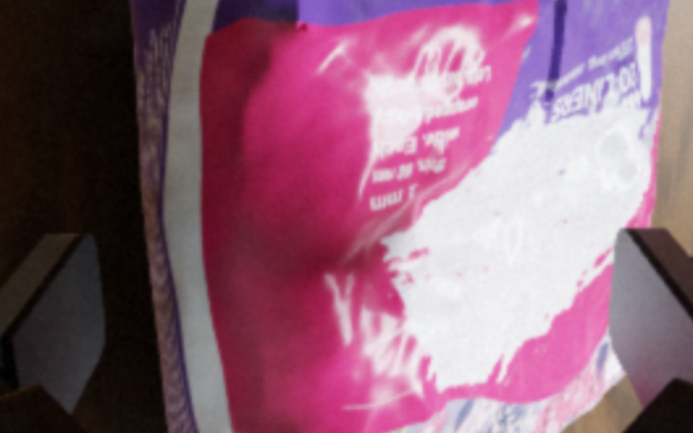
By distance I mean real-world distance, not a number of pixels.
Between pixel <171, 98> and pixel <24, 429>, the distance is 0.065 m.
The z-distance from the camera to pixel <245, 308> is 0.146 m.
In this photo, of pixel <24, 429> and pixel <452, 82>, the more distant one is pixel <452, 82>.
The Euclidean distance from pixel <374, 35> to pixel <337, 342> measures 0.050 m.
distance from pixel <452, 82> to pixel <245, 308> is roughly 0.049 m
Pixel <171, 98> appears at a camera distance of 0.138 m.
